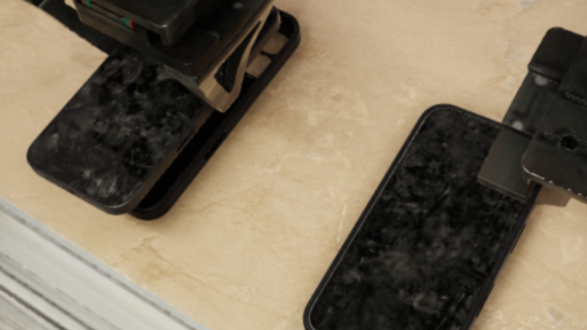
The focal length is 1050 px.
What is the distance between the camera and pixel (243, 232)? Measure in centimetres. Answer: Approximately 55.9 centimeters
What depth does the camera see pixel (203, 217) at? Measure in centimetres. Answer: Approximately 56.7 centimeters
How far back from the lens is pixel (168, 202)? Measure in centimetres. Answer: Approximately 56.3 centimeters
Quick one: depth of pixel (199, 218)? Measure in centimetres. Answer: Approximately 56.7 centimeters
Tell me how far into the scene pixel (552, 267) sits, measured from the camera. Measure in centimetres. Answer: Approximately 52.6 centimeters
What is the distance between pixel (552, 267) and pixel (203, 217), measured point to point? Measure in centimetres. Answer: Approximately 18.4 centimeters
